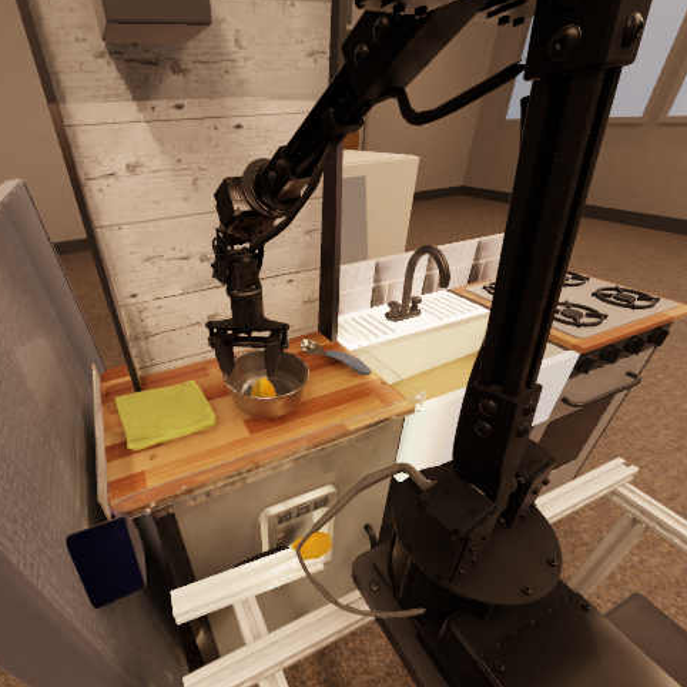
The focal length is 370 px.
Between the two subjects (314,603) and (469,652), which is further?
(314,603)

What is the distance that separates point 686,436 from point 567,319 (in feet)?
2.985

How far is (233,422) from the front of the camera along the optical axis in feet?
1.503

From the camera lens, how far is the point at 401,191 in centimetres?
146.2

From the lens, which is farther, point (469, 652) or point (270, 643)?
point (270, 643)

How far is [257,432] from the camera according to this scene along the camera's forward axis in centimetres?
44.8

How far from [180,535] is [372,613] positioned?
11.40 inches

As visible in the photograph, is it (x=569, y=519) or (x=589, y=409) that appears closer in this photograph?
(x=589, y=409)

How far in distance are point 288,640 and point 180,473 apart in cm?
19.9

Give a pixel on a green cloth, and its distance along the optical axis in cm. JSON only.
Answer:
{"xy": [180, 405], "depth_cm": 46.2}

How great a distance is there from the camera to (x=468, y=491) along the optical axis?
22.8 cm

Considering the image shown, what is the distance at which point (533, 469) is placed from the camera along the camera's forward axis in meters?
0.248

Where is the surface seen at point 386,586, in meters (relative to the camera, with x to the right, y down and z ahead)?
(0.026, 0.196, 0.295)

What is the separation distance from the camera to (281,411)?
1.522 feet

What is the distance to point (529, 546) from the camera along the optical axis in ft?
0.832

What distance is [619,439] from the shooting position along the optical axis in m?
1.323

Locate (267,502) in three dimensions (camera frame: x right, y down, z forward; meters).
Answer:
(-0.112, 0.216, 0.466)

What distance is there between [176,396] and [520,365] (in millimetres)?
432
